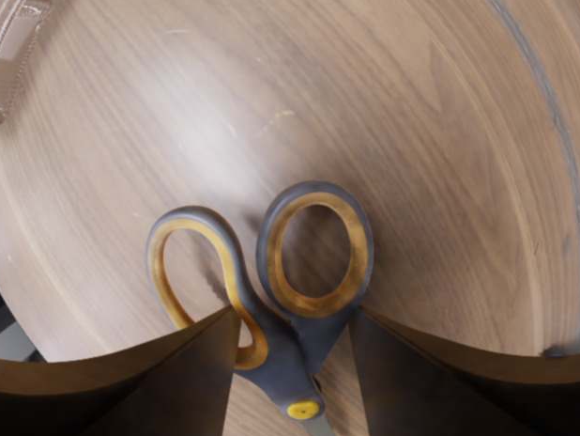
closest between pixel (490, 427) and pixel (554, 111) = pixel (490, 427)
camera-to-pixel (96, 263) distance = 12 centimeters
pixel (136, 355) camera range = 4 centimeters
